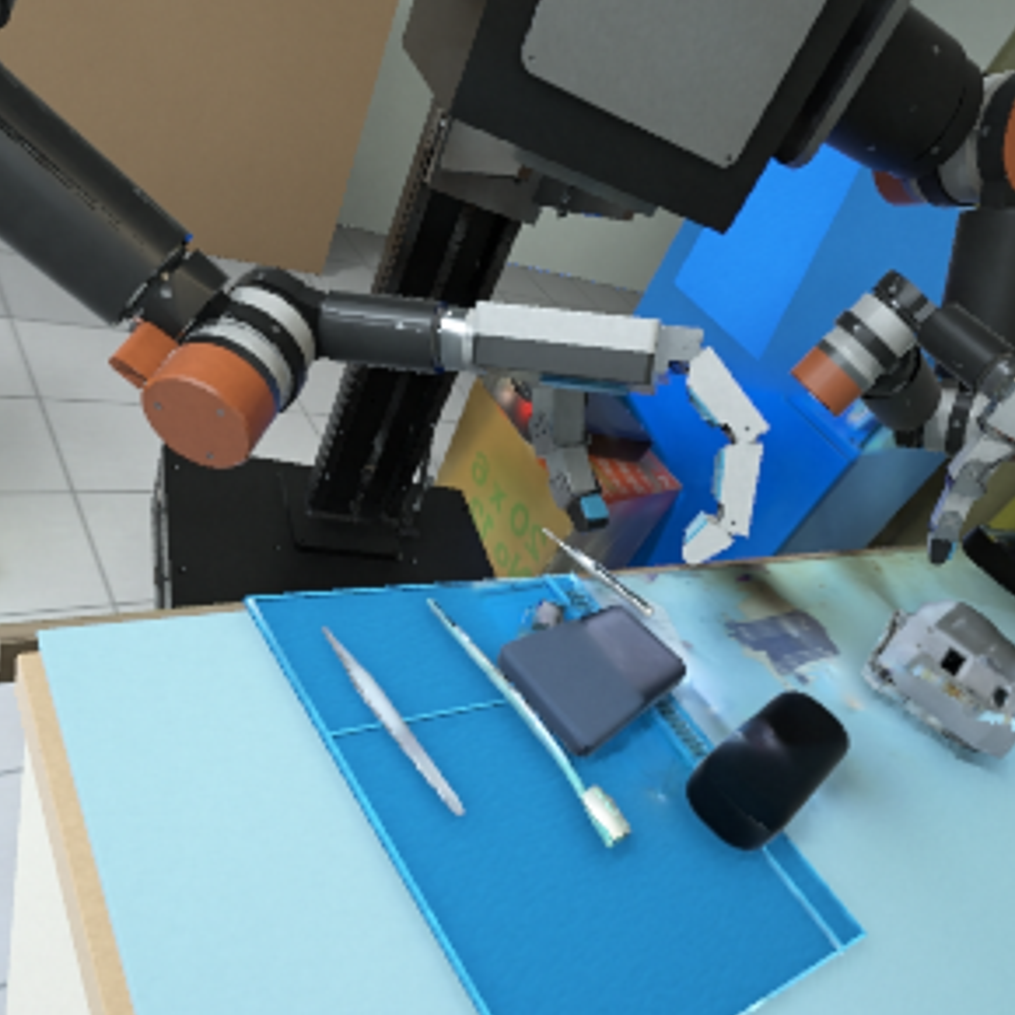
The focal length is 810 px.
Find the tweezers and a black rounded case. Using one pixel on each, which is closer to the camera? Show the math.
Tweezers: pixel (446, 792), depth ≈ 40.7 cm
Black rounded case: pixel (733, 792), depth ≈ 45.6 cm
Comparison: 40.7 < 45.6
Closer to the camera: tweezers
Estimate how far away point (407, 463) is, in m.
1.22
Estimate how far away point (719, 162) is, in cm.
74.0
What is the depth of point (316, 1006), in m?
0.32
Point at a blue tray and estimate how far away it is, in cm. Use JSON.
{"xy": [495, 887], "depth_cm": 39.1}
